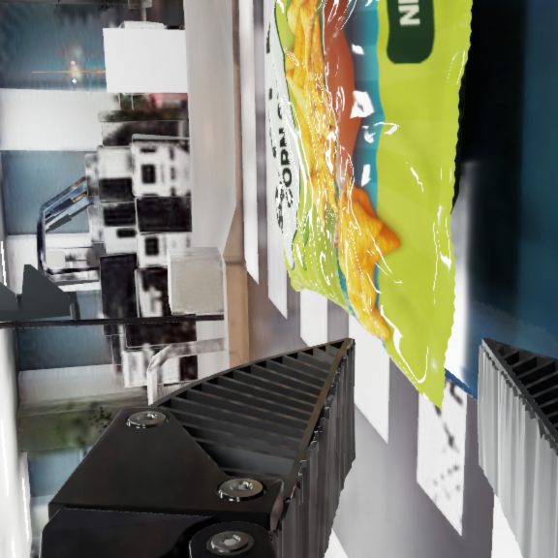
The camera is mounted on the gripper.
<question>Distance from the end of the fingers to the green snack bag located at column 355, row 116, please. (Unit: mm)</question>
<answer>145 mm</answer>
<question>how much to nudge the hand left or right for pixel column 359, row 191
(Unit: mm)</question>
<answer>left 13 mm</answer>
<question>Pixel column 359, row 191: still ahead of the fingertips after they advance 200 mm in the direction they face? (Y/N)</question>
<answer>N</answer>
